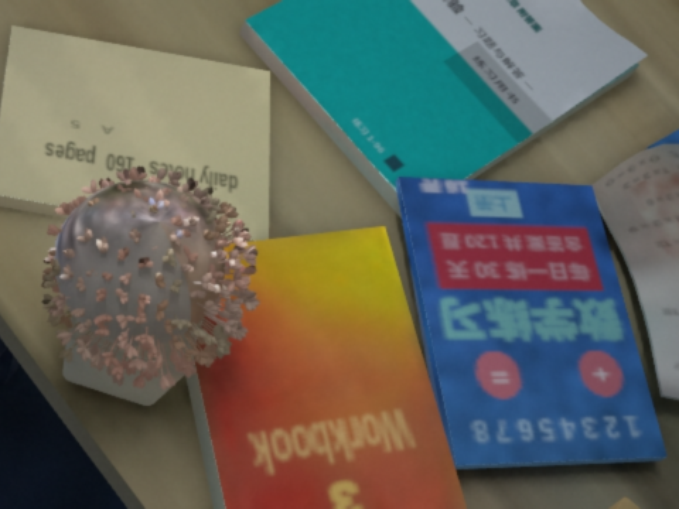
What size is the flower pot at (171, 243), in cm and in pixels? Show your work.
True span: about 12.3 cm
Opposite edges: (49, 313), (257, 251)
Apparent span = sqrt((257 - 49)^2 + (313 - 251)^2) = 217 px
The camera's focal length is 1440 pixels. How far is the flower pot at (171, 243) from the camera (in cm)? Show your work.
Distance from the camera = focal length * true span / apparent span = 1440 * 12.3 / 217 = 81.6 cm
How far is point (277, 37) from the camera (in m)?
1.05
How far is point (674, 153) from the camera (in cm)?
111.7
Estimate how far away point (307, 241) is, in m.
0.97
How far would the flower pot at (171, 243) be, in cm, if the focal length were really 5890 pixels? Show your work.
Distance from the camera = focal length * true span / apparent span = 5890 * 12.3 / 217 = 333.9 cm
